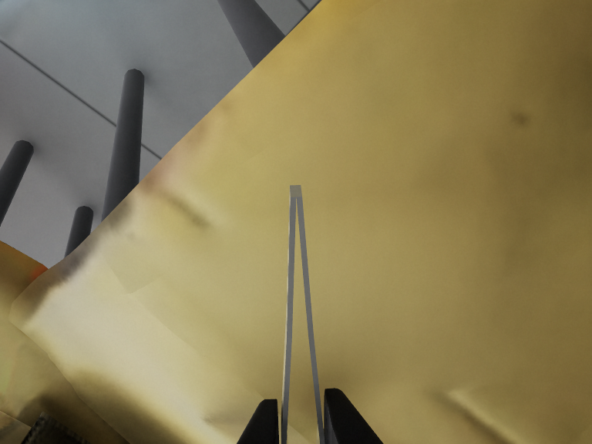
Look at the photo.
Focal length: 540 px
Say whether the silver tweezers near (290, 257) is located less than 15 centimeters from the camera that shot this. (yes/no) Yes
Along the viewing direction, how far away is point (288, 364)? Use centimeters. Depth: 9.2 centimeters.
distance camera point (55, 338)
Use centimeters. Depth: 19.7 centimeters.
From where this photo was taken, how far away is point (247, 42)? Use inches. It's about 15.1 inches away.
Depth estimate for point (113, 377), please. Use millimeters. Roughly 203 millimeters.
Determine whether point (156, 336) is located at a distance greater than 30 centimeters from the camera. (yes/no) No
